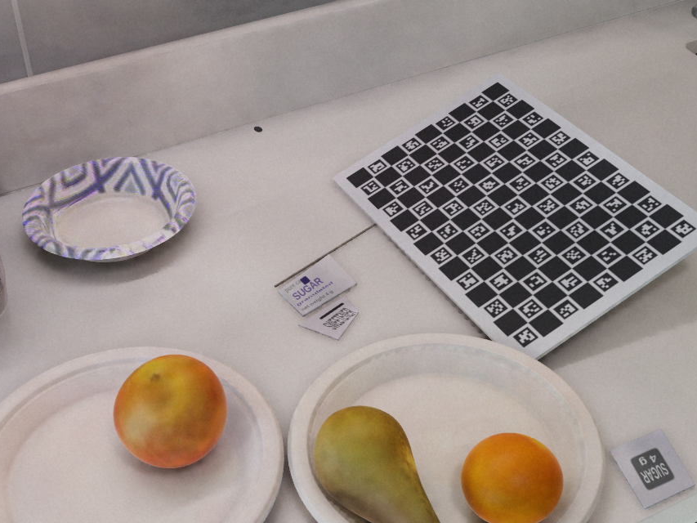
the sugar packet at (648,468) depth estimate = 76.0 cm
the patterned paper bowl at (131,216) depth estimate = 99.0 cm
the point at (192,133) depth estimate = 108.5 cm
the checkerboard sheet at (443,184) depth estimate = 98.4 cm
